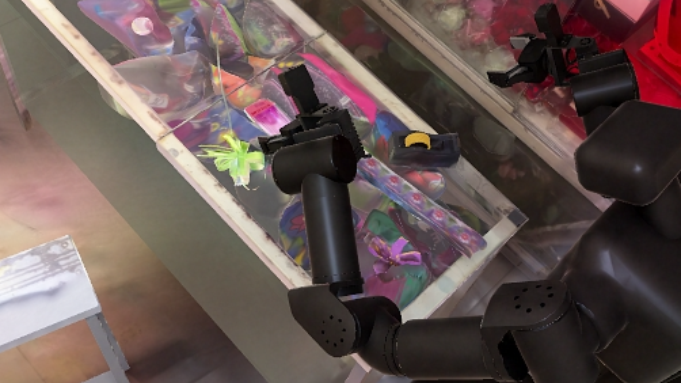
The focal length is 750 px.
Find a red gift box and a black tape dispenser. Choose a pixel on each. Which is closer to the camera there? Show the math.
Red gift box: at (653, 52), depth: about 186.8 cm
Black tape dispenser: at (438, 155), depth: about 151.2 cm
Compare the depths: 151.2 < 186.8
Answer: black tape dispenser
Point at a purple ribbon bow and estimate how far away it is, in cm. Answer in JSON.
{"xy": [414, 258], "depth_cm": 138.0}
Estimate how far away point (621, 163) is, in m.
0.925
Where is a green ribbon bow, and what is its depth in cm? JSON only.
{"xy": [235, 166], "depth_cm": 142.5}
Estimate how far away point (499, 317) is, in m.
0.929
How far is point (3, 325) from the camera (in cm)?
133.5
